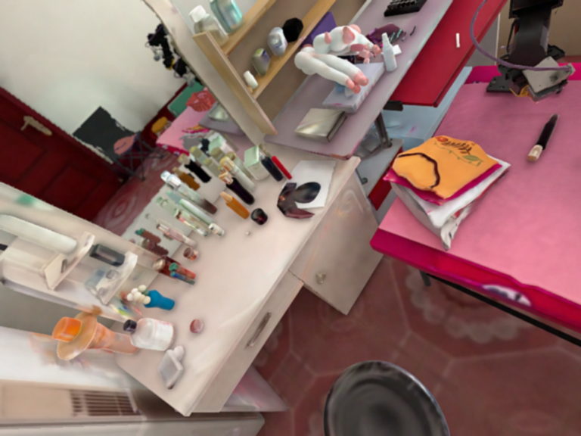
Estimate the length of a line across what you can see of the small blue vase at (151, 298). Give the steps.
True span ≈ 14.6 cm
Edge pixels: (131, 290), (172, 308)
Span in the image = √((172 - 131)² + (308 - 290)²) = 45 px
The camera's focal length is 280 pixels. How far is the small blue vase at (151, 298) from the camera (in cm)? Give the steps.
Distance from the camera = focal length · true span / span in the image = 280 · 14.6 / 45 = 90.8 cm
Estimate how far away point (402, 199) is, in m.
0.88
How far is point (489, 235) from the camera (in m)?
0.73
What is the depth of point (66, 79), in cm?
71.9
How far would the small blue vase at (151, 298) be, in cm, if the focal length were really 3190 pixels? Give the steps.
Distance from the camera = focal length · true span / span in the image = 3190 · 14.6 / 45 = 1035.0 cm
